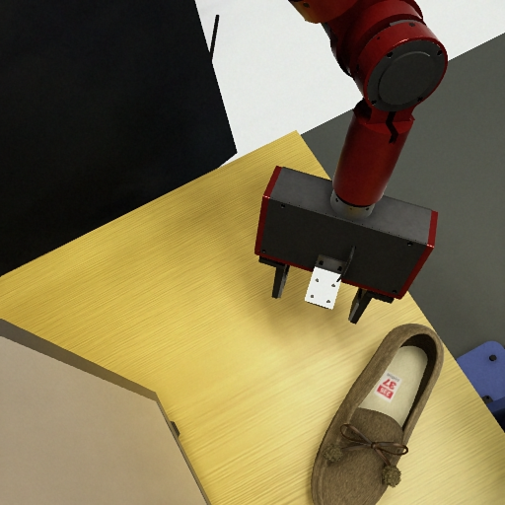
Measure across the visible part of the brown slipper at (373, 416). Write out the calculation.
Physical size ≈ 8.5 cm
Edges: (340, 404), (412, 431)
Apparent size = sqrt((412 - 340)^2 + (431 - 404)^2) = 77 px
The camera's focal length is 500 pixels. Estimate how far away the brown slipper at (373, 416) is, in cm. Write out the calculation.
Distance from the camera = focal length * physical size / apparent size = 500 * 8.5 / 77 = 55.2 cm
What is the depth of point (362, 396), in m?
0.571
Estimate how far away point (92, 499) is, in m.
0.264
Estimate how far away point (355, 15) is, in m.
0.330
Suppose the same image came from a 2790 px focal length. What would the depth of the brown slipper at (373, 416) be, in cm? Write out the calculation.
Distance from the camera = focal length * physical size / apparent size = 2790 * 8.5 / 77 = 308.0 cm
